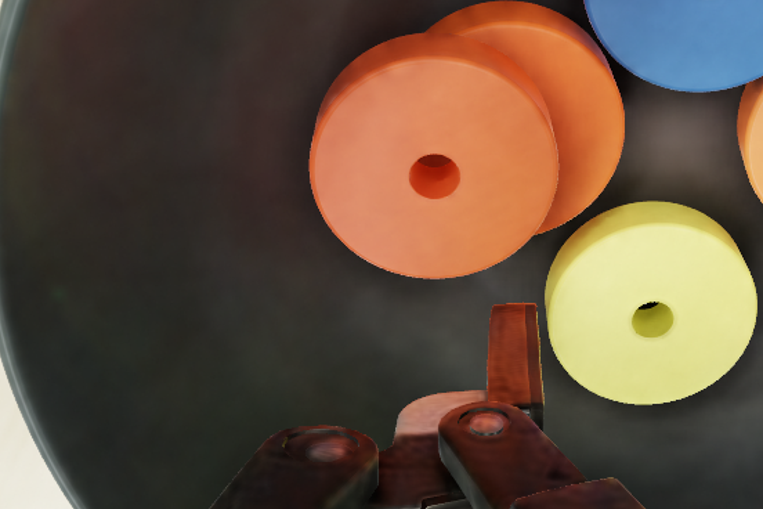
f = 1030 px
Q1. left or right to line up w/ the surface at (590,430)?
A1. Left

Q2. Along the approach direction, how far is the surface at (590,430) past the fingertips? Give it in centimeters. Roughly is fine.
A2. Approximately 2 centimeters

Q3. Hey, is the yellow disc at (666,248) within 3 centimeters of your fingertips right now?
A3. Yes

